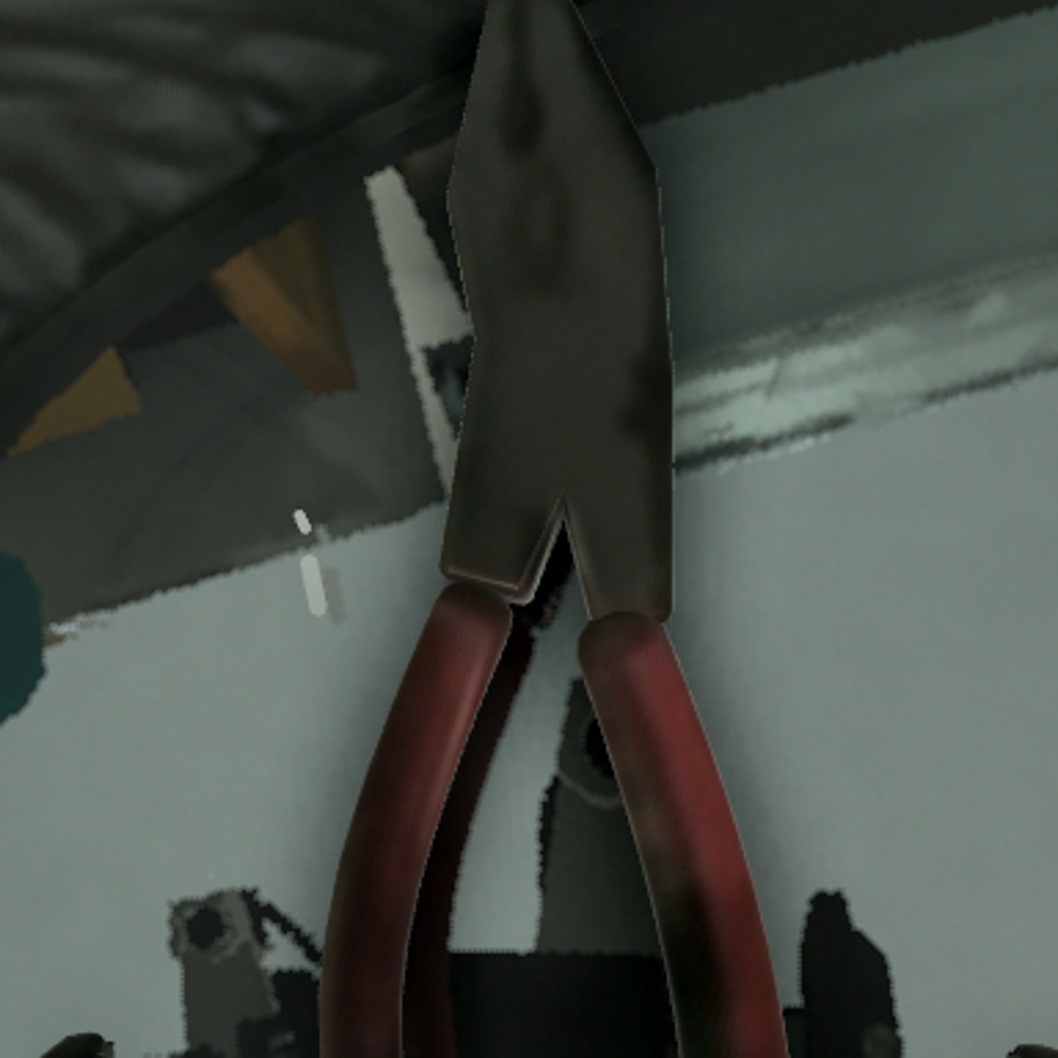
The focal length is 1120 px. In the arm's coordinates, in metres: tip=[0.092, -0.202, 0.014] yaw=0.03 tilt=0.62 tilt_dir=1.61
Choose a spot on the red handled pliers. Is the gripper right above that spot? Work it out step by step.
Red handled pliers: pixel (522, 144)
Where the gripper would land: (563, 970)
Error right in the picture ≈ -0.005 m
Error up in the picture ≈ 0.100 m
Picture right, in the arm's axes = (cos(yaw), sin(yaw)) = (cos(0.03), sin(0.03)) = (1.000, 0.030)
Picture up, in the arm's axes = (-sin(yaw), cos(yaw)) = (-0.030, 1.000)
Move = error right · picture right + error up · picture up = -0.005 · (1.000, 0.030) + 0.100 · (-0.030, 1.000) = (-0.008, 0.100) m
New position = tip + move = (0.092, -0.202) + (-0.008, 0.100) = (0.084, -0.102) m
Distance to move = √((-0.008)² + 0.100²) = 0.100 m
Lined up (within 0.02 m)? 0.100 ≥ 0.02, so no
